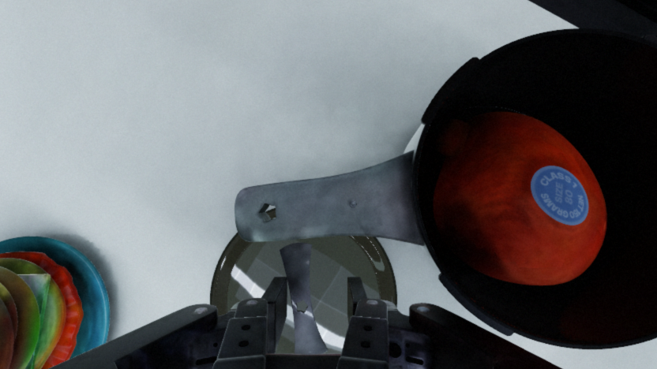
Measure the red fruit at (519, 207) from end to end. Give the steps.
True span ≈ 6.8 cm
Opposite edges: (517, 282), (523, 114)
Span in pixels = sqrt((523 - 517)^2 + (282 - 114)^2) = 168 px
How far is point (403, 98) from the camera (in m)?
0.198
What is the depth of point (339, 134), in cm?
19.4
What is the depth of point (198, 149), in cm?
19.2
